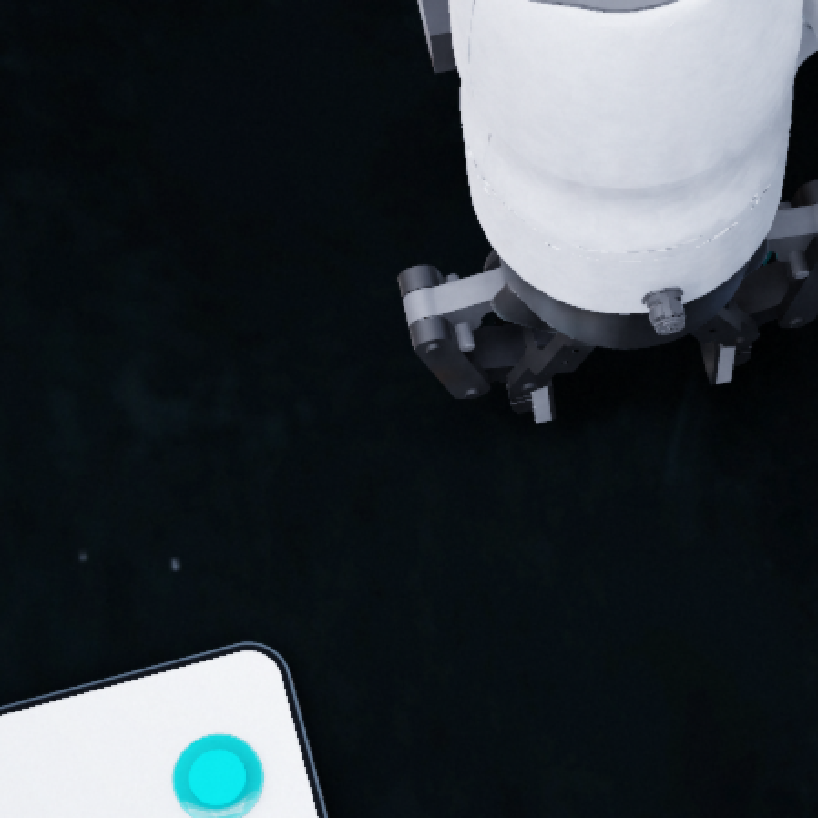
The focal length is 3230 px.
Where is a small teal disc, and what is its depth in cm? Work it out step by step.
Pixel: (214, 762)
Endpoints: (185, 810), (251, 745)
Apparent size = √((251 − 185)² + (810 − 745)²) = 93 px
Physical size ≈ 2.9 cm
Distance = focal length × physical size / apparent size = 3230 × 2.9 / 93 = 100.7 cm
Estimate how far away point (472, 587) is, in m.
1.069
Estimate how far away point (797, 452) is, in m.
1.083
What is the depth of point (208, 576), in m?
1.071
